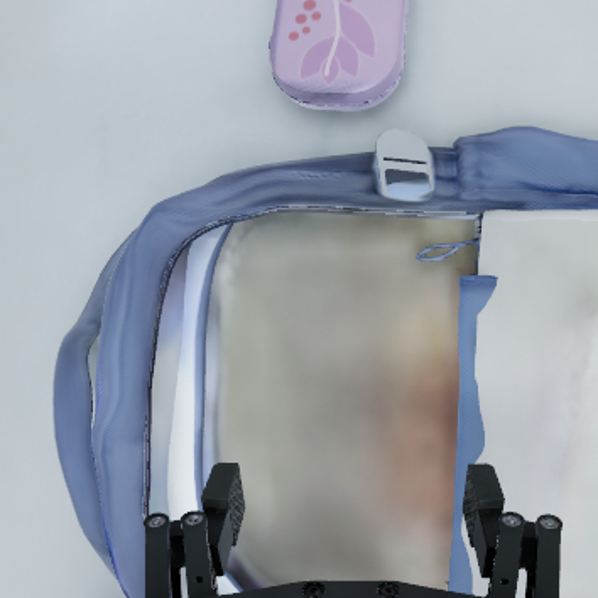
Question: Could you estimate how far the purple pencil case near x=355, y=36 is from the camera, in centimetres?
Answer: 31.0

Question: Which is closer to the camera if you compare the surface at x=494, y=504 and the surface at x=318, y=411?
Answer: surface at x=494, y=504

Question: From the camera, how far is the surface at x=161, y=438, in centimetres?
Answer: 33.7

Question: Nearer to camera: the surface at x=389, y=139, or the surface at x=277, y=514?
Answer: surface at x=389, y=139

Question: Give the depth of the surface at x=85, y=338 relative to the camera. (in centimetres)
Answer: 31.1

Question: How far away from the viewer does the surface at x=396, y=350 sit, in centimetres?
Answer: 33.9

Question: How far are the surface at x=396, y=350 and the purple pencil case near x=355, y=36 from each other, in centimetres?
Answer: 19.2

